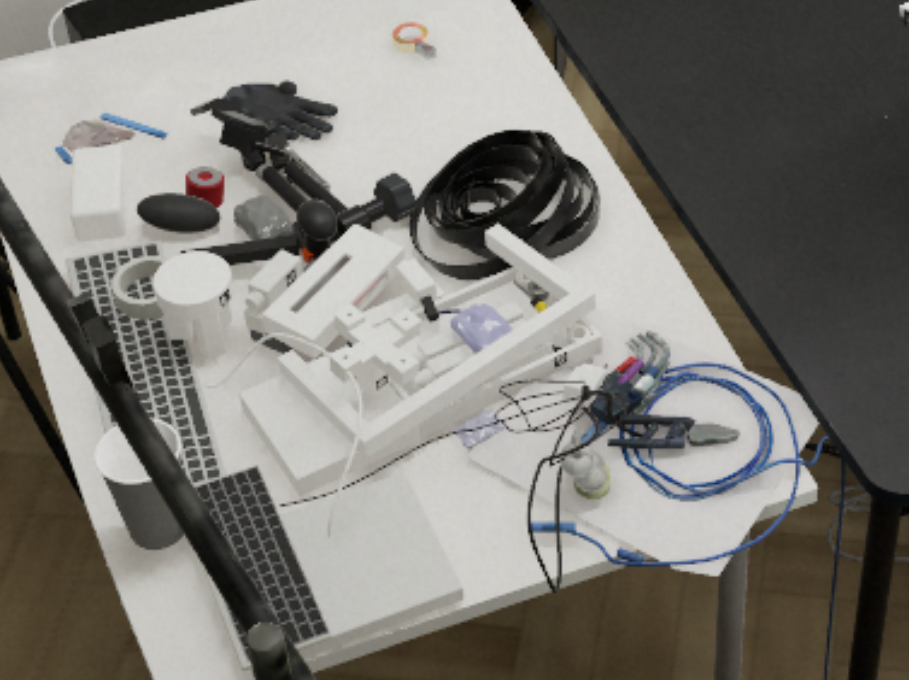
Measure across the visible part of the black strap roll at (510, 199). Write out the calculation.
Actual span ≈ 26.0 cm
Edges: (410, 228), (592, 176)
Span in the image = √((592 - 410)² + (228 - 176)²) = 189 px
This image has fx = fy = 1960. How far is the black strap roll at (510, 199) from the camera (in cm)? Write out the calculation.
Depth = focal length · actual span / span in the image = 1960 · 26.0 / 189 = 269.6 cm
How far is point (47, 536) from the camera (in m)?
3.183
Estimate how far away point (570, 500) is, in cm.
229.2
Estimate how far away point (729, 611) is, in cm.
255.8
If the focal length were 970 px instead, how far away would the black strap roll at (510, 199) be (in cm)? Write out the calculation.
Depth = focal length · actual span / span in the image = 970 · 26.0 / 189 = 133.4 cm
